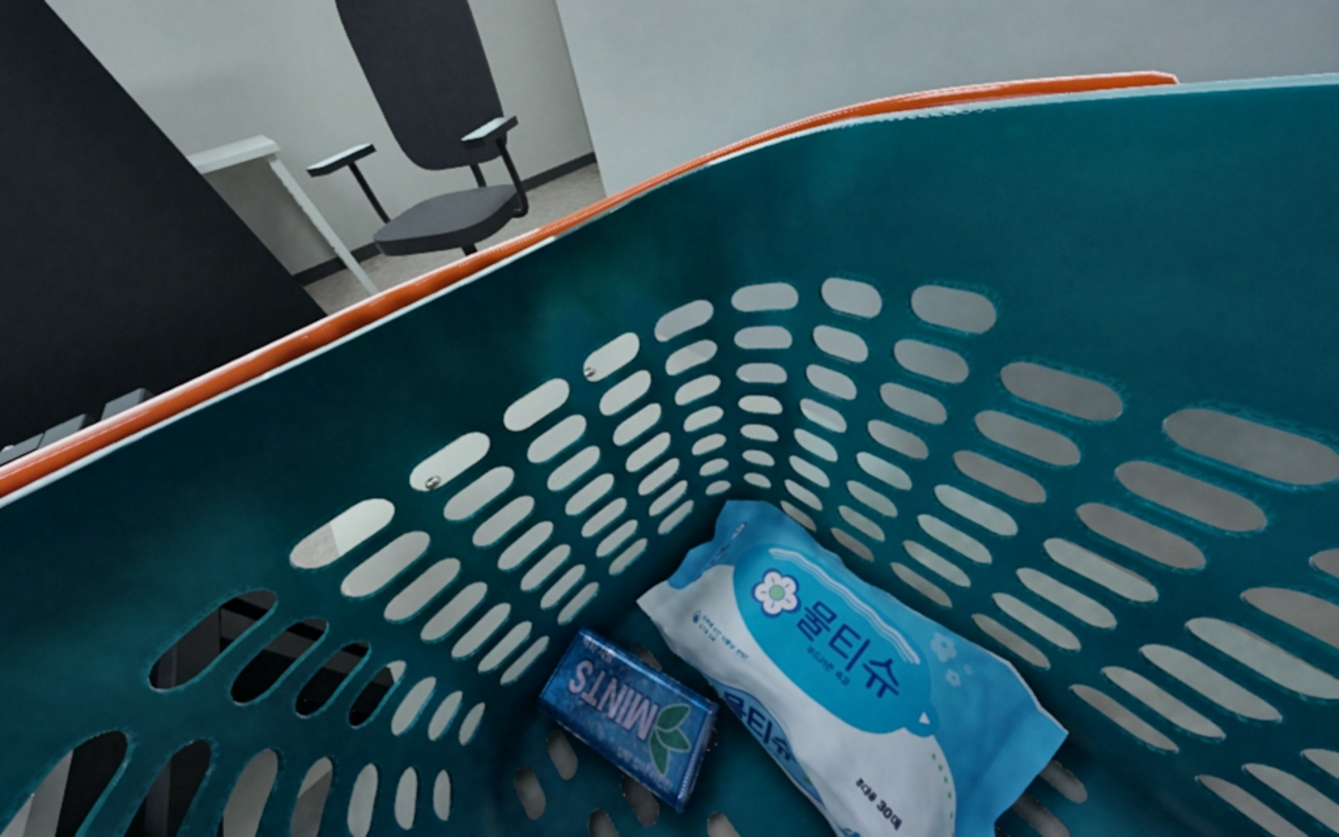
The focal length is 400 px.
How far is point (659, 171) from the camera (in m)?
0.280
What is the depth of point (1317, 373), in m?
0.078
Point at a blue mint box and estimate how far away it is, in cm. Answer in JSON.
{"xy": [576, 696], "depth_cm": 18.7}
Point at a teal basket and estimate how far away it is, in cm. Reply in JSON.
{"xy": [1163, 221], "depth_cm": 8.2}
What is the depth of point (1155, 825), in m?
0.146
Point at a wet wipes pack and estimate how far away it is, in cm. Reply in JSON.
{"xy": [895, 705], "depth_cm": 14.0}
